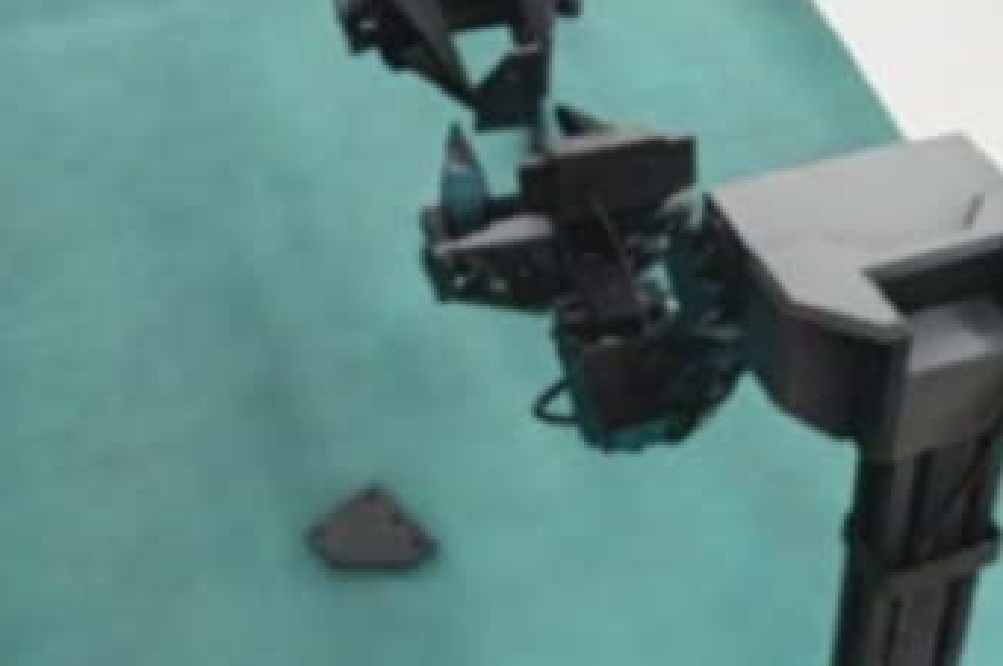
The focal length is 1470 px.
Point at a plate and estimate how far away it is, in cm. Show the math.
Position in the image: (346, 540)
Opposite edges: (342, 568), (403, 507)
Apparent size = sqrt((403 - 342)^2 + (568 - 507)^2) = 86 px
Physical size ≈ 5.1 cm
Depth = focal length * physical size / apparent size = 1470 * 5.1 / 86 = 87.2 cm
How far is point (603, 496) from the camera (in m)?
0.886
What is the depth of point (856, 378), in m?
0.418
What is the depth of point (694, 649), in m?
0.826
